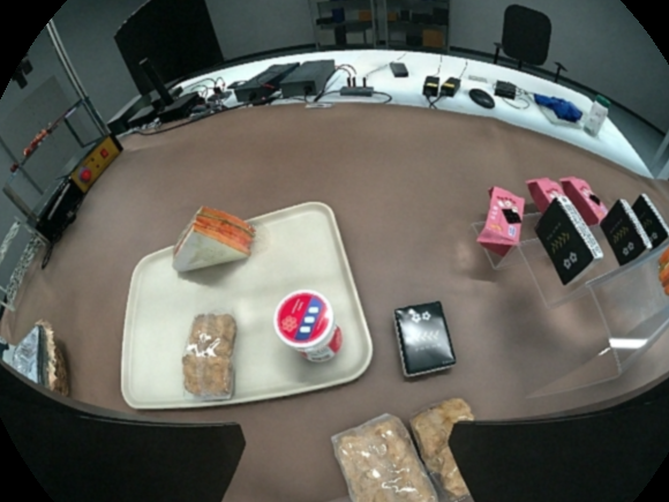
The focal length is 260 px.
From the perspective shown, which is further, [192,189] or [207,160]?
[207,160]

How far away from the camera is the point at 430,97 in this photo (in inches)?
24.68

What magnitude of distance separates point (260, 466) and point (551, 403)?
350 millimetres

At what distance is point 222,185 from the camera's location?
0.486 m

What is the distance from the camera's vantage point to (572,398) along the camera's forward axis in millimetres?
188

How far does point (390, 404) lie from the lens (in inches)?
9.44

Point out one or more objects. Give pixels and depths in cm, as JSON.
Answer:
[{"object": "pink pack", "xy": [502, 231], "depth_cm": 26.2}, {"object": "wrapped sandwich", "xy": [225, 244], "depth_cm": 32.0}, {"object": "wrapped snack", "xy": [389, 488], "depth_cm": 15.6}, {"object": "machine", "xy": [98, 157], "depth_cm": 68.1}, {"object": "black pack", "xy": [577, 249], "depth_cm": 16.2}, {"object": "clear display rack", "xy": [624, 312], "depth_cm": 10.6}]

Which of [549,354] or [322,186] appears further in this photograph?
[322,186]

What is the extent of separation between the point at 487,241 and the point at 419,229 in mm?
111

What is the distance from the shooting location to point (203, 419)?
24.7 cm

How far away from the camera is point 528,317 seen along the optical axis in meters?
0.261

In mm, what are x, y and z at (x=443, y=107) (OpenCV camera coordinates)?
(288, -387, 585)

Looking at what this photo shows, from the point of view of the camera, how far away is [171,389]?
26.9cm

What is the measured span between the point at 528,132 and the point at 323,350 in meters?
0.687

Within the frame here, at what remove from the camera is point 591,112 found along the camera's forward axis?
45.2 centimetres

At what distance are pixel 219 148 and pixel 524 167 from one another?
697mm

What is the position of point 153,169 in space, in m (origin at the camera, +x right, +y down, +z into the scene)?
(-0.523, -0.239, 0.605)

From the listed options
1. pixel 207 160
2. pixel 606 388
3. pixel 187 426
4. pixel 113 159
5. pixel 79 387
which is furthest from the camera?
pixel 113 159
